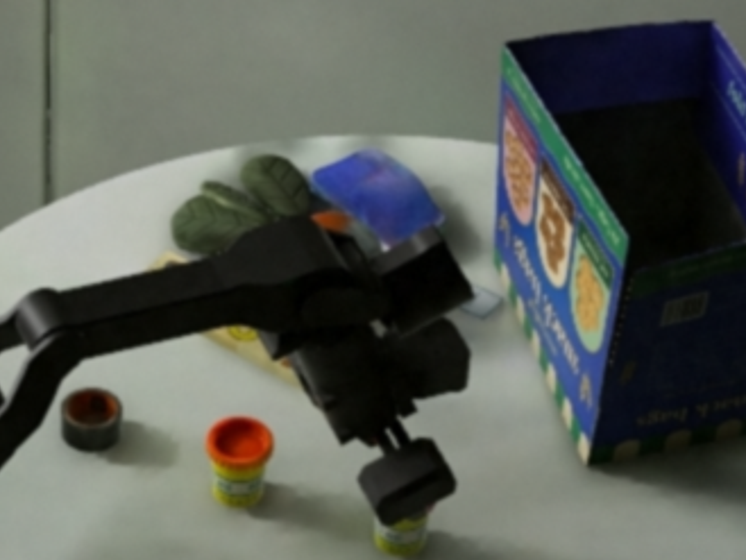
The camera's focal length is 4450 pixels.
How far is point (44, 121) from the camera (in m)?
4.198
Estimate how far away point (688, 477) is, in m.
3.428
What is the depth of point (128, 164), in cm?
419.4
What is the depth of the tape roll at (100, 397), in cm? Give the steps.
Actual size: about 5.3 cm
Edges: (91, 387), (91, 453)
Size in pixels = 453 - 387 = 66 px
Depth = focal length * actual size / size in pixels = 4450 * 5.3 / 66 = 357.3 cm
